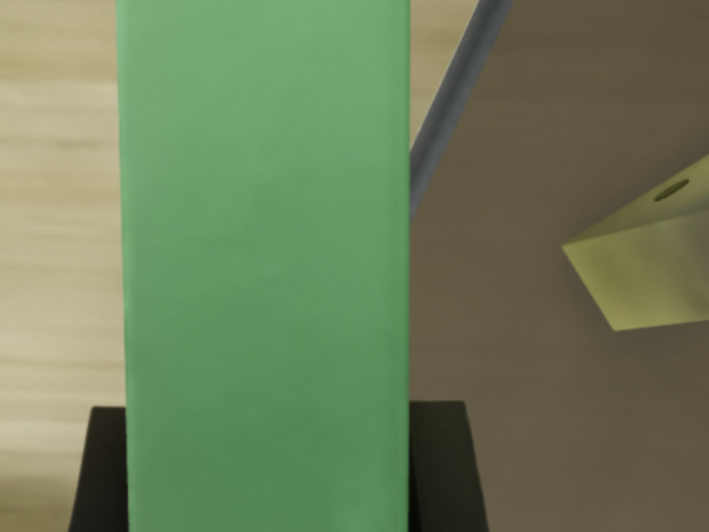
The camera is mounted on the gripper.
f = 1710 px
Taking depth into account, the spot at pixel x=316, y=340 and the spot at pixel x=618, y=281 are 21.2 centimeters apart.
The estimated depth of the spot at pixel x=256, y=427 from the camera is 11.5 centimeters.
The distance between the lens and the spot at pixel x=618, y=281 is 32.1 centimeters.
